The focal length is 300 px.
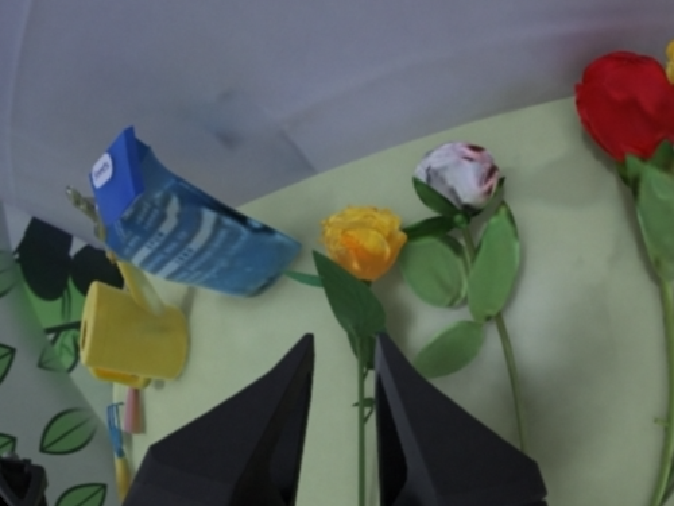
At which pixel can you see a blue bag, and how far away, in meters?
(228, 247), 0.198 meters

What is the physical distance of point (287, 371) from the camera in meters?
0.08

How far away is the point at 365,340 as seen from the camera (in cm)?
17.1

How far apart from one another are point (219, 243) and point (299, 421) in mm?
138

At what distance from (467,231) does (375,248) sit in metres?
0.05

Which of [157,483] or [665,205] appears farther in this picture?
[665,205]

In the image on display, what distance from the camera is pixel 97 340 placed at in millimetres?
214

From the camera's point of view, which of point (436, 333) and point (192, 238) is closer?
point (436, 333)

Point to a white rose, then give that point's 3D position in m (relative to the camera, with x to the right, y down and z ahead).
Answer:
[463,184], at (0.064, -0.034, 0.139)

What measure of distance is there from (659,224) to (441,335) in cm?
13.4

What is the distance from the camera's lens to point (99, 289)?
237 millimetres

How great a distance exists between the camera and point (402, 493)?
49 millimetres

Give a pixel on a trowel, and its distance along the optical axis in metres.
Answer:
[135,423], 0.314 metres

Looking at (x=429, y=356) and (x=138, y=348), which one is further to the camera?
(x=138, y=348)

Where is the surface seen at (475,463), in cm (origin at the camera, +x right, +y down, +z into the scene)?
(2.2, 3.5, 3.7)

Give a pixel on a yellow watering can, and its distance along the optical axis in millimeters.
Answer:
(155,347), 265 millimeters

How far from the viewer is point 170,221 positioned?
16.7 cm

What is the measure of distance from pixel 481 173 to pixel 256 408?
141 mm

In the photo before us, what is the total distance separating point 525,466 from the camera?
3.3cm

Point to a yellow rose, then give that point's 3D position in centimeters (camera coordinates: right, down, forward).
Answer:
(348,290), at (0.6, 2.0, 15.9)

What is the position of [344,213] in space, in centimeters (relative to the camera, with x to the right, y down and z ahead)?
(0.4, -2.1, 16.3)

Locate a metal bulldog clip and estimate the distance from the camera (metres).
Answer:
[78, 203], 0.159 metres

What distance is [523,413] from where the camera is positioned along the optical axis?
115mm
